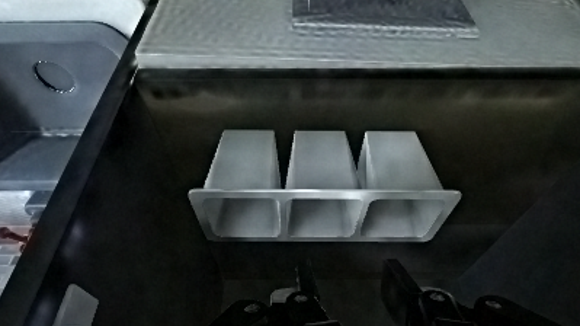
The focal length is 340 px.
Check: point (61, 22) lies to the left of the end effector? Return a boolean.

True

Determine the axial distance between the fingertips and the three-compartment container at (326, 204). Roughly is fine.

5 centimeters.

Homework: in the wrist camera image, how far above or below the gripper axis is point (61, 22)? Roughly is fine.

14 centimeters up.

How far off are the gripper fingertips from point (339, 149)? Roughly is fine.

7 centimeters.

does the gripper's pointing line pass within 1 centimeter of the three-compartment container
Return a boolean.

False

